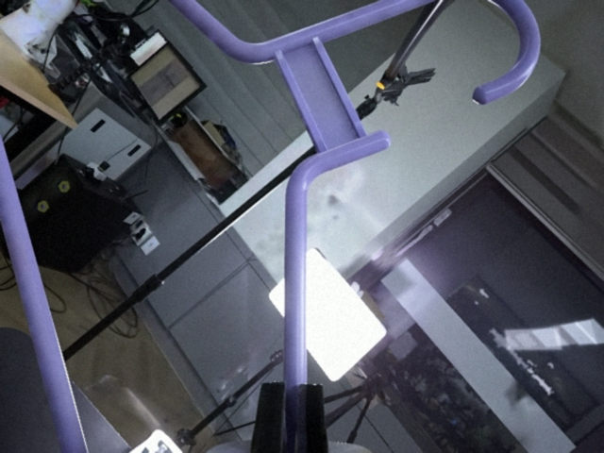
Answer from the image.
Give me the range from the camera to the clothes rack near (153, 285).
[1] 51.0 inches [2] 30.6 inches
[1] 51.0 inches
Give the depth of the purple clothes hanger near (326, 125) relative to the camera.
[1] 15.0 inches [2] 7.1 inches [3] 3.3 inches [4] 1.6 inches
[2] 7.1 inches
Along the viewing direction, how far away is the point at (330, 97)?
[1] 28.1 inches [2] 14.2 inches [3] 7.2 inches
[3] 7.2 inches
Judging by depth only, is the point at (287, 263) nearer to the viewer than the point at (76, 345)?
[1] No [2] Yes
[2] Yes
